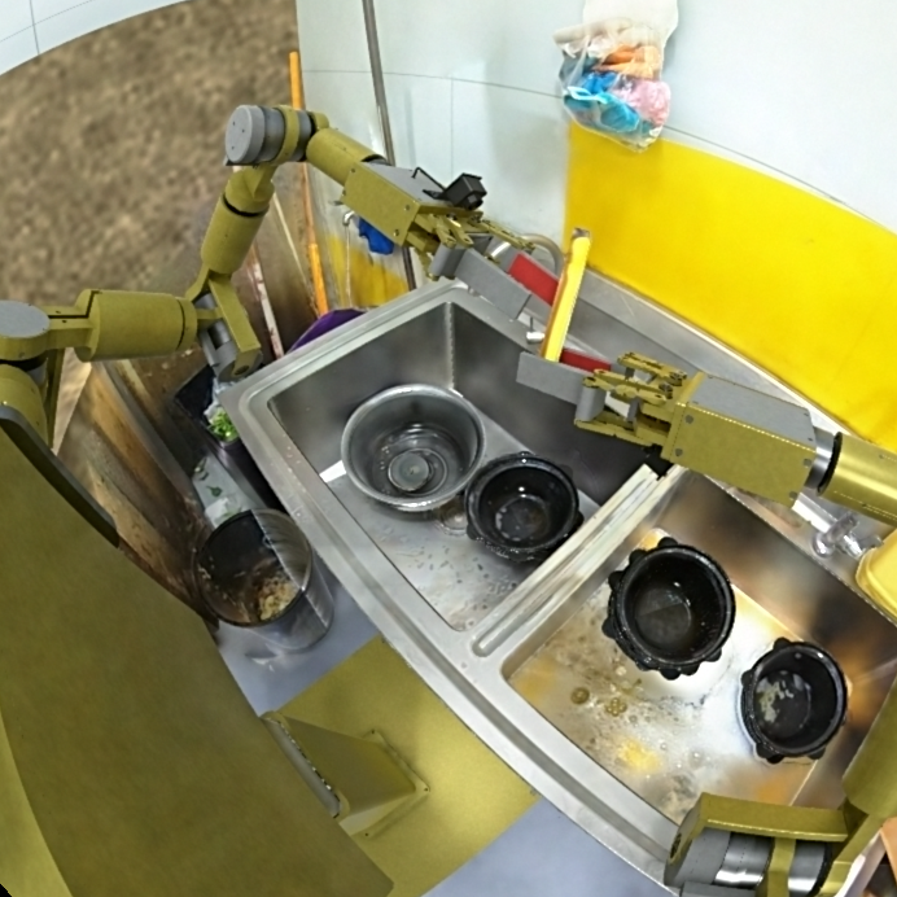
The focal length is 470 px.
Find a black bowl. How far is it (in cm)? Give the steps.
Location: (539, 495)
Edge pixels: (464, 502), (579, 502)
Apparent size = 579 − 464 = 115 px
Physical size ≈ 19.5 cm
Depth = focal length × physical size ÷ apparent size = 470 × 19.5 ÷ 115 = 79.7 cm
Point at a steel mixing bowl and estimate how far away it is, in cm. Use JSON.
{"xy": [437, 427], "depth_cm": 99.0}
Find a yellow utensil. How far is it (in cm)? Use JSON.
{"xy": [577, 259], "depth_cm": 32.0}
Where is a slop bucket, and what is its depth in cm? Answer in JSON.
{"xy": [265, 570], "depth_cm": 120.4}
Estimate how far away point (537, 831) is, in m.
0.868
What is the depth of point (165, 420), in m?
1.360
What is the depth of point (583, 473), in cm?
89.2
